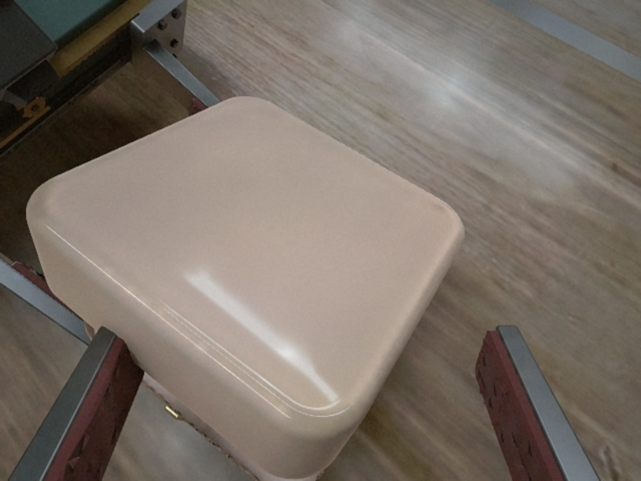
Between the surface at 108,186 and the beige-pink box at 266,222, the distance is 4.1 centimetres.
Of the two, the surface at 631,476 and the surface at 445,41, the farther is the surface at 445,41.
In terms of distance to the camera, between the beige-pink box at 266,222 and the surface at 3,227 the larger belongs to the surface at 3,227.
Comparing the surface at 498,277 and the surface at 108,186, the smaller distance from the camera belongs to the surface at 108,186.
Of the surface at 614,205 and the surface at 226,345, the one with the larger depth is the surface at 614,205.
